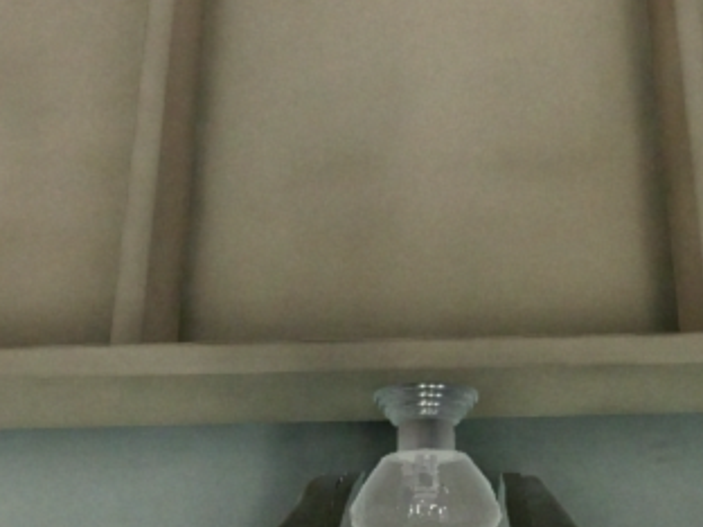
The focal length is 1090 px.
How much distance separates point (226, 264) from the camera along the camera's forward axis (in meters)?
0.158

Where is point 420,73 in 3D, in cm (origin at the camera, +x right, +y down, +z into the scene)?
(1.0, -2.9, 16.6)

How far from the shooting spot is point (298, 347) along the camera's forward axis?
0.126 metres

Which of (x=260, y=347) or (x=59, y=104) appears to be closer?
(x=260, y=347)

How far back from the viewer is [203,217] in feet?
0.528

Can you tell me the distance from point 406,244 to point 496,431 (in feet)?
0.097

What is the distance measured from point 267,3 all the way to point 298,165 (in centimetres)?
2.9

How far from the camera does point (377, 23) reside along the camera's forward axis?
0.170 m

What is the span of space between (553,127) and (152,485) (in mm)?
77

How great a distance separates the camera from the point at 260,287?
0.156 m

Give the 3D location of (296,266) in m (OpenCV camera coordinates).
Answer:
(-0.008, 0.000, 0.157)

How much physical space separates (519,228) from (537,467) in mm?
34

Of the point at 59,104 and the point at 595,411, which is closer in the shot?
the point at 595,411

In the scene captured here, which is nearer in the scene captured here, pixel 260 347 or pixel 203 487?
pixel 260 347

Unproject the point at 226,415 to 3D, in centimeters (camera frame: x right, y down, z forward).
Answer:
(-1.6, 2.0, 14.8)

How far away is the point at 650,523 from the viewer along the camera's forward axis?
148 millimetres

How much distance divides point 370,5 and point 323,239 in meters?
0.040

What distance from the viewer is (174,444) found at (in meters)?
0.158

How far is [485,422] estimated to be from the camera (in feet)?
0.509

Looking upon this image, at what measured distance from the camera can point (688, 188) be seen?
14.1cm

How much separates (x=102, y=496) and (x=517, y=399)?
0.059 m
